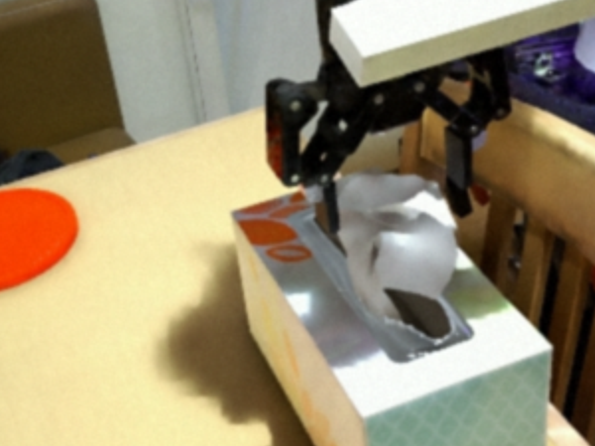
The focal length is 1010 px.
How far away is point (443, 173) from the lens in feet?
3.167

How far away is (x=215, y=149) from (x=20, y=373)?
0.344 m

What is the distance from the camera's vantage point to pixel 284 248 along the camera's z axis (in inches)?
27.39

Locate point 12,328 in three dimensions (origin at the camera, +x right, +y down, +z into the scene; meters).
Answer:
(-0.240, 0.089, 0.840)

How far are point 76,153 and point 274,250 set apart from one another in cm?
111.3

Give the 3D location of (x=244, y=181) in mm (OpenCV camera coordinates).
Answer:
(-52, -41, 988)

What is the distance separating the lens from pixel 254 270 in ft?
2.351

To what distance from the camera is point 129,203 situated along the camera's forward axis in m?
0.977

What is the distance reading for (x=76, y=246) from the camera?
3.040 ft

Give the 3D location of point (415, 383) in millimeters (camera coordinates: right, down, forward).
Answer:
(66, 90, 581)

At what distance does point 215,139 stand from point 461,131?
0.480 meters

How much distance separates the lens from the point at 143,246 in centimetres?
91.6

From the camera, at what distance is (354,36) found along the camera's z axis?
0.464m

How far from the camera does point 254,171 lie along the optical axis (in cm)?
100.0

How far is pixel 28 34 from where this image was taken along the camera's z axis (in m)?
1.671
